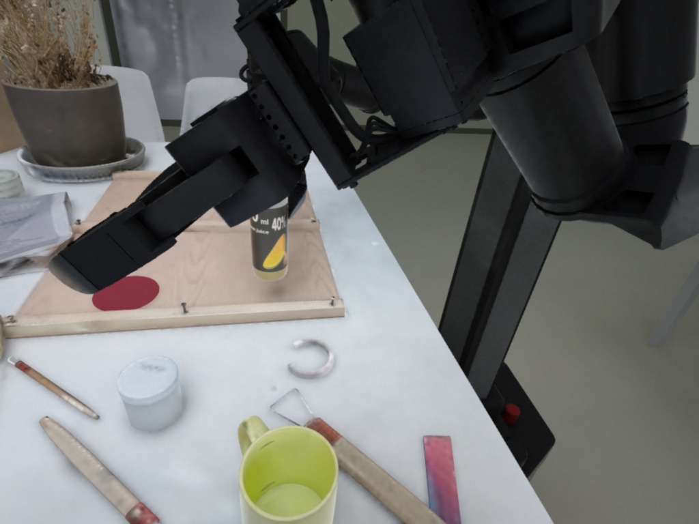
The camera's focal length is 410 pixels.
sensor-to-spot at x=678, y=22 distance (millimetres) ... 323
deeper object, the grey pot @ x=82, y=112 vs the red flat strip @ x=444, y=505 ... grey pot
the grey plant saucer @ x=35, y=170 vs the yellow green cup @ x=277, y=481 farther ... grey plant saucer
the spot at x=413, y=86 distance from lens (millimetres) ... 203
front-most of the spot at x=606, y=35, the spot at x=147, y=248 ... spot at x=147, y=248
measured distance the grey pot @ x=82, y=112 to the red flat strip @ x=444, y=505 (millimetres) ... 1018
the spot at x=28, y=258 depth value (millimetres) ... 682
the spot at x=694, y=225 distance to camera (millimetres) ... 340
